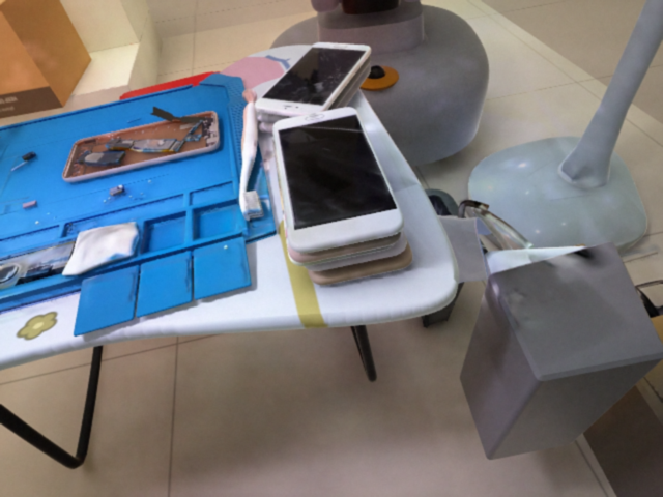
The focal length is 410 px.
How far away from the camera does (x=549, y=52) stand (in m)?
1.404

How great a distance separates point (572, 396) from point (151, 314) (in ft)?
1.065

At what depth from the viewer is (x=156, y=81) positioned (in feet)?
5.030

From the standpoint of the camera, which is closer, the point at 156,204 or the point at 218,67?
the point at 156,204

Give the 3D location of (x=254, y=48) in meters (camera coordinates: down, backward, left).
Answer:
(-0.819, -1.655, 0.315)

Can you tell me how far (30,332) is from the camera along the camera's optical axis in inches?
11.35

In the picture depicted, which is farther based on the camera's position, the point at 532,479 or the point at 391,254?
the point at 532,479

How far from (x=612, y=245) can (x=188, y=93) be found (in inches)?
19.26

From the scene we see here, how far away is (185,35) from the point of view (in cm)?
181.4

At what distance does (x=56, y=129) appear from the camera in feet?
1.579

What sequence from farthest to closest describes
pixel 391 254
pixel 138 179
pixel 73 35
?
1. pixel 73 35
2. pixel 138 179
3. pixel 391 254

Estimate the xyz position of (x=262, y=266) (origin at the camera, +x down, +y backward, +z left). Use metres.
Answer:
(0.014, -0.305, 0.052)

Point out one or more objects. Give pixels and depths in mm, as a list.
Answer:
- phone screen [335,180]: 290 mm
- white cloth [85,259]: 301 mm
- brown phone housing [186,123]: 451 mm
- phone logic board [121,144]: 428 mm

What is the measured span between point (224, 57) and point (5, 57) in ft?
2.491

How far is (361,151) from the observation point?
309 millimetres

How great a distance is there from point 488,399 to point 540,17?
1.743 m

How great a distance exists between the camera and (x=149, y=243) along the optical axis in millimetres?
327

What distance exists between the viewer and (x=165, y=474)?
2.037ft
